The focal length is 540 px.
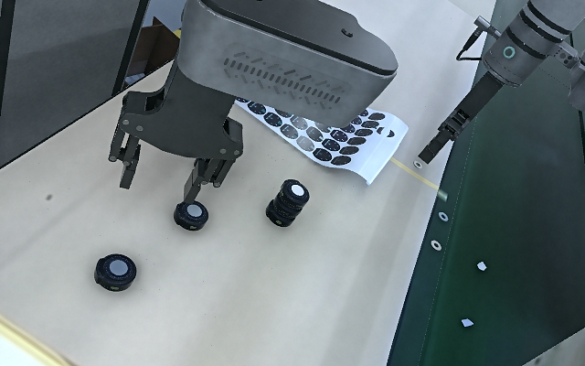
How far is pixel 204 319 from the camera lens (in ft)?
1.43

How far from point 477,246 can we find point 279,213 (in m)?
0.30

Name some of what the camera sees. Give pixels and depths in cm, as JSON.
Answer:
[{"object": "round black puck", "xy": [120, 269], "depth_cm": 41.8}]

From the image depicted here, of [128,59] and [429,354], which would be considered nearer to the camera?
[429,354]

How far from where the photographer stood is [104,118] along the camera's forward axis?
21.07 inches

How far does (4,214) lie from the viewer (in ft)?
1.37

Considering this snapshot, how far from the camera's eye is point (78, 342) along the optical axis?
1.246 feet

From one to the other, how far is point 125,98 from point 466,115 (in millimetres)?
446

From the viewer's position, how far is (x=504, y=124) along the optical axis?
99.5 cm

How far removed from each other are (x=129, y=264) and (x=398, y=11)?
0.88 m

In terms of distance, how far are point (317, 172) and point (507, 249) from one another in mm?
295

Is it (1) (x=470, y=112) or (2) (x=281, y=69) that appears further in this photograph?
(1) (x=470, y=112)

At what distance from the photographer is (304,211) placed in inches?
22.73

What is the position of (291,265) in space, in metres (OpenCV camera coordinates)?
(-0.001, 0.080, 0.518)

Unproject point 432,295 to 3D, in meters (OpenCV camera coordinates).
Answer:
(0.153, 0.122, 0.583)

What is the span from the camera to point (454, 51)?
110.5cm

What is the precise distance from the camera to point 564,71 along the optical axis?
1.40 m

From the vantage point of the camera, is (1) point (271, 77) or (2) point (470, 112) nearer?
(1) point (271, 77)
